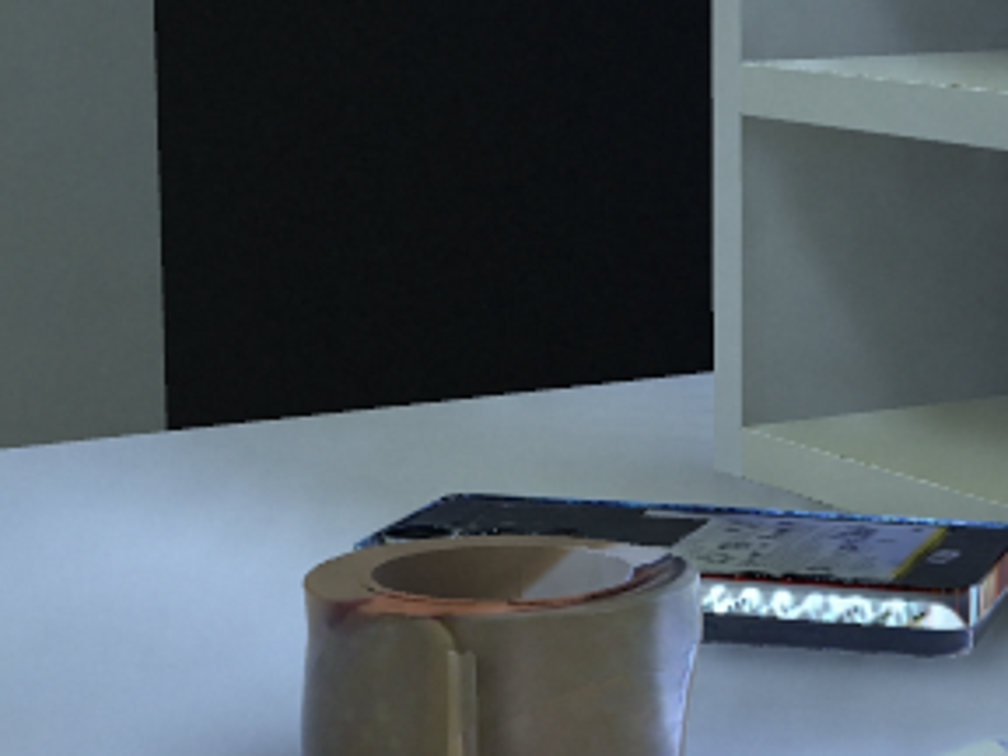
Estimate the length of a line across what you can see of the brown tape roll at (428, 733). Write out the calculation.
Real span ≈ 8.3 cm
Opposite edges: (301, 679), (692, 679)
Span in the image = 692 − 301 = 391 px
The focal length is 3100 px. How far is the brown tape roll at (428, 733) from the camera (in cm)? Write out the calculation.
Distance = focal length × real span ÷ span in the image = 3100 × 8.3 ÷ 391 = 65.8 cm
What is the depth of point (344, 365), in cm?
166.1
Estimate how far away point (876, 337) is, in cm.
101.1
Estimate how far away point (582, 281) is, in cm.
143.0
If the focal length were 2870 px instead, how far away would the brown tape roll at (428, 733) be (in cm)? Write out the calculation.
Distance = focal length × real span ÷ span in the image = 2870 × 8.3 ÷ 391 = 60.9 cm
